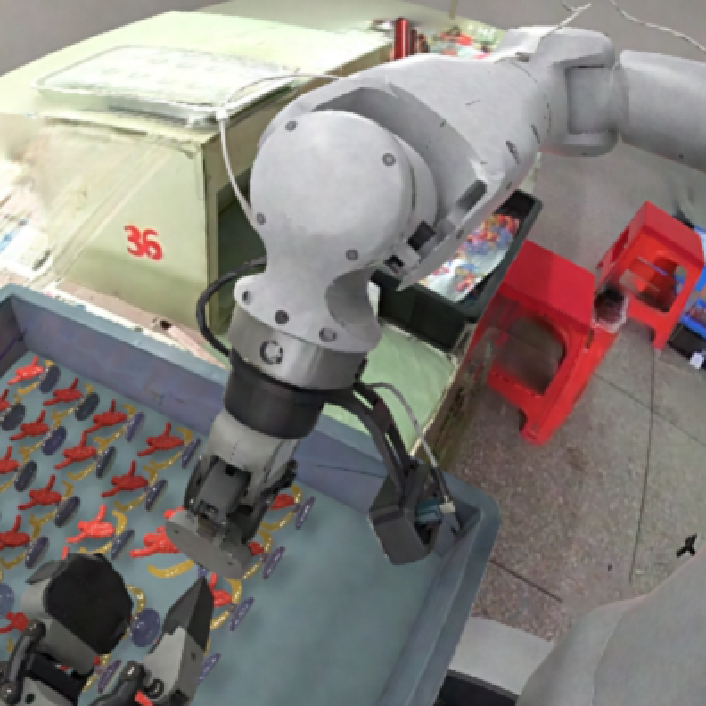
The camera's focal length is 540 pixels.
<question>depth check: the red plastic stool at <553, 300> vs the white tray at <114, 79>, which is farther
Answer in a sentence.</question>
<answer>The red plastic stool is the more distant one.</answer>
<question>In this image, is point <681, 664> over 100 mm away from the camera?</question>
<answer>Yep.</answer>
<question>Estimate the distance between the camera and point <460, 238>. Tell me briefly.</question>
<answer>264 mm.</answer>
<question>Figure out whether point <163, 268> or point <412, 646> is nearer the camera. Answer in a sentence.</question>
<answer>Point <412, 646> is the nearer one.</answer>
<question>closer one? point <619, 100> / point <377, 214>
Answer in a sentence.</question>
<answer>I'd say point <377, 214>.</answer>
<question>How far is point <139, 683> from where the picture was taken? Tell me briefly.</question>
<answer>About 166 mm from the camera.</answer>
